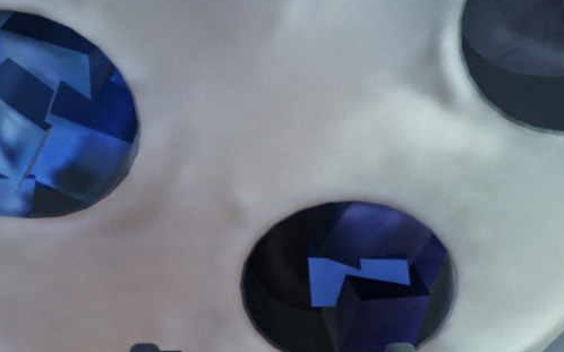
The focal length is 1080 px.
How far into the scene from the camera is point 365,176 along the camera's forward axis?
0.158 m

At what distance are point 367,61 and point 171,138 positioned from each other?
0.031 meters

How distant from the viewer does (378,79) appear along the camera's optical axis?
0.150 metres

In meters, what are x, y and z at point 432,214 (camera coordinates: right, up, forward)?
(0.023, -0.006, 0.162)

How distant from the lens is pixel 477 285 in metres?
0.169

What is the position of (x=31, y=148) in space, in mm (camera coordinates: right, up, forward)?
(-35, 4, 153)

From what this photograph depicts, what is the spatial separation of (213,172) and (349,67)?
1.03 inches

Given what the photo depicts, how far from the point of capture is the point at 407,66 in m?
0.148

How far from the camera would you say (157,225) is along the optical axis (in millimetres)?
165

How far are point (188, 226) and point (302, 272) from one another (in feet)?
0.090

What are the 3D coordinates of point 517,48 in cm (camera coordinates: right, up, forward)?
(3.6, 2.0, 16.5)

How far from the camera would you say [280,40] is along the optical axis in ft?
0.481

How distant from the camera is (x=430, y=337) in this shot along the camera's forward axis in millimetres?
175

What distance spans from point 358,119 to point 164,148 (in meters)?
0.028

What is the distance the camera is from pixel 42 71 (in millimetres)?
154

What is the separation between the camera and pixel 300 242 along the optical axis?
0.180m
